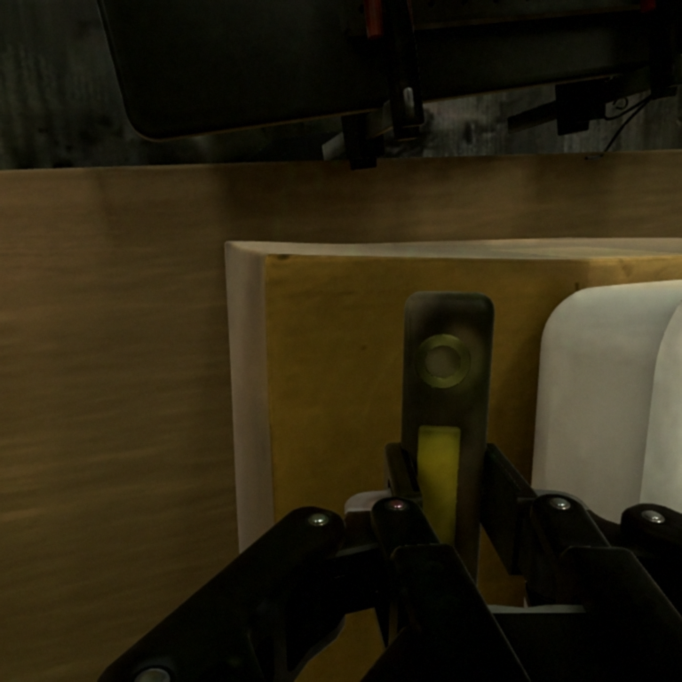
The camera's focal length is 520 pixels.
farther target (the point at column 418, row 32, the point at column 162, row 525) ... the point at column 162, row 525
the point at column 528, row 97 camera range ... 125.5 centimeters
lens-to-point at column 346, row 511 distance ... 12.9 centimeters
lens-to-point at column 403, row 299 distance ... 22.7 centimeters
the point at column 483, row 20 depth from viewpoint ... 38.5 centimeters
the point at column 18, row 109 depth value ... 97.7 centimeters
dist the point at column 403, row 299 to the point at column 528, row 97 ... 124.9 centimeters
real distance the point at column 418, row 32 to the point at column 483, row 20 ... 4.9 centimeters
